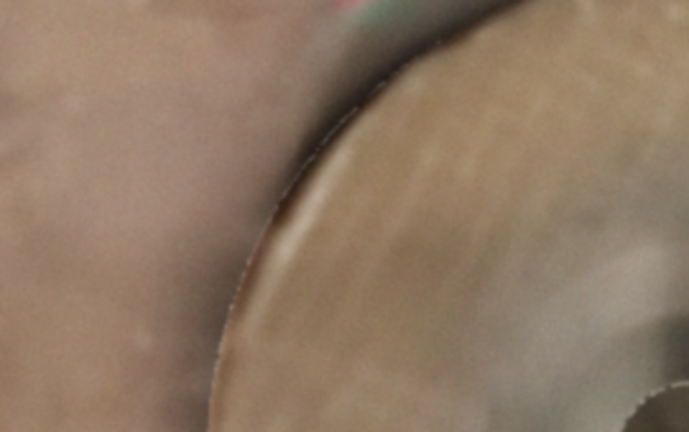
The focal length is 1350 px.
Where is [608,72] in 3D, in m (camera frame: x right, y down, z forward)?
(0.038, -0.020, 0.194)

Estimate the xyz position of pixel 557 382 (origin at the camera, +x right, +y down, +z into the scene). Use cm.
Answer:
(3.2, 2.5, 19.9)

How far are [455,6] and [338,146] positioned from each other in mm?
31

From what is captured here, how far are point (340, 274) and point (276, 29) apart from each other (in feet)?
0.131

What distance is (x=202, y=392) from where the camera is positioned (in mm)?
205

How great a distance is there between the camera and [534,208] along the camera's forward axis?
0.194 meters

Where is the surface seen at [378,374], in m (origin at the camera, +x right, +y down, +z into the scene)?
(0.005, 0.023, 0.193)

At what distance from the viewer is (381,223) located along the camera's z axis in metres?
0.194

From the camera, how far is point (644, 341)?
20.0cm

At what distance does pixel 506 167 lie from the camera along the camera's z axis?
7.62 inches

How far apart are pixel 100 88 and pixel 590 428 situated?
0.090 m

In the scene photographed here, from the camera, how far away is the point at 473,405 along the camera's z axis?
7.60 inches

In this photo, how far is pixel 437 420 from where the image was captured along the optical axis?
0.193 m

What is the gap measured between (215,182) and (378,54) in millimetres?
31

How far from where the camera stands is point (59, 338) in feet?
0.674

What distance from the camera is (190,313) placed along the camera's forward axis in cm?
20.6

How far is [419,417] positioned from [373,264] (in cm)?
2.3
